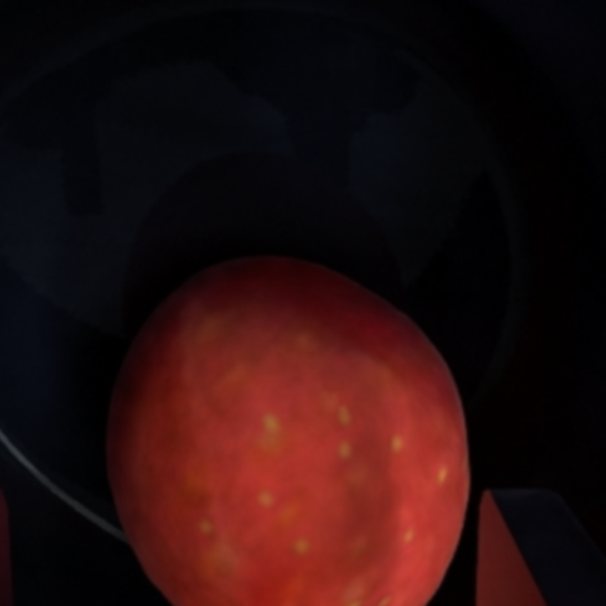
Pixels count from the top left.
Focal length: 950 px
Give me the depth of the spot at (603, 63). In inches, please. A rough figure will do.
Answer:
4 inches
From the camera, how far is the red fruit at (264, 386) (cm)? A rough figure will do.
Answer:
11 centimeters
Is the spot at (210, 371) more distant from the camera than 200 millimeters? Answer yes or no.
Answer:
No
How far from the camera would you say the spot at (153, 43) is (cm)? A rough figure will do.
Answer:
13 centimeters
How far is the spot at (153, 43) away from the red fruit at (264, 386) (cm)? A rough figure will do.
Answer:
5 centimeters
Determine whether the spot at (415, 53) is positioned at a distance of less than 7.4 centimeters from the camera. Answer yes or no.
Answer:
No
